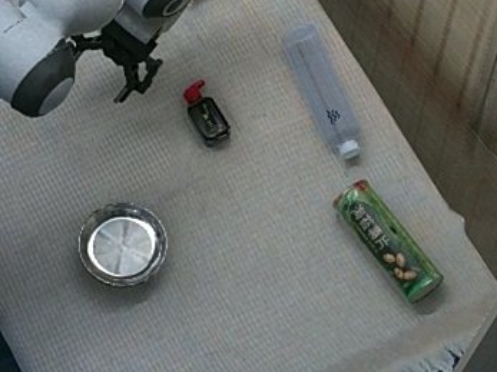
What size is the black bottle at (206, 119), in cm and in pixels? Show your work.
Real size: about 8.2 cm
Edges: (195, 100), (221, 143)
Size in the image = sqrt((221 - 195)^2 + (143 - 100)^2) = 50 px
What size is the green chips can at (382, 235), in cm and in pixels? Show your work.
Real size: about 20.7 cm
Edges: (348, 192), (429, 294)
Size in the image = sqrt((429 - 348)^2 + (294 - 192)^2) = 130 px
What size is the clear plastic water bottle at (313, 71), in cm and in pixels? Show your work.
Real size: about 21.2 cm
Edges: (294, 27), (345, 141)
Size in the image = sqrt((345 - 294)^2 + (141 - 27)^2) = 125 px
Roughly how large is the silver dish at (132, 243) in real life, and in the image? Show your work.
Real size: about 14.2 cm
Edges: (77, 243), (167, 243)
Size in the image = 167 - 77 = 90 px
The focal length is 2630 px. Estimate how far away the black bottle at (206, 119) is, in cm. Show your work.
Distance = focal length * real size / size in the image = 2630 * 8.2 / 50 = 431.3 cm
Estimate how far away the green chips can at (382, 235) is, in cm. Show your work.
Distance = focal length * real size / size in the image = 2630 * 20.7 / 130 = 418.8 cm
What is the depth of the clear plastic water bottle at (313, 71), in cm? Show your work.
Distance = focal length * real size / size in the image = 2630 * 21.2 / 125 = 446.0 cm
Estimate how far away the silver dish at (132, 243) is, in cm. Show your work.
Distance = focal length * real size / size in the image = 2630 * 14.2 / 90 = 415.0 cm
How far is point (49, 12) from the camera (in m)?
3.644
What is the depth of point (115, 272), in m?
4.134
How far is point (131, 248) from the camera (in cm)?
415.4
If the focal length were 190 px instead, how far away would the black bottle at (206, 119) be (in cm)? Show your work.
Distance = focal length * real size / size in the image = 190 * 8.2 / 50 = 31.2 cm
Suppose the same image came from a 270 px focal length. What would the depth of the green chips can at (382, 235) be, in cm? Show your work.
Distance = focal length * real size / size in the image = 270 * 20.7 / 130 = 43.0 cm
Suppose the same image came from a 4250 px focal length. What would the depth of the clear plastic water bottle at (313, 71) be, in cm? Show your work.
Distance = focal length * real size / size in the image = 4250 * 21.2 / 125 = 720.8 cm
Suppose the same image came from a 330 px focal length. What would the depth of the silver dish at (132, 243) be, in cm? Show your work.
Distance = focal length * real size / size in the image = 330 * 14.2 / 90 = 52.1 cm
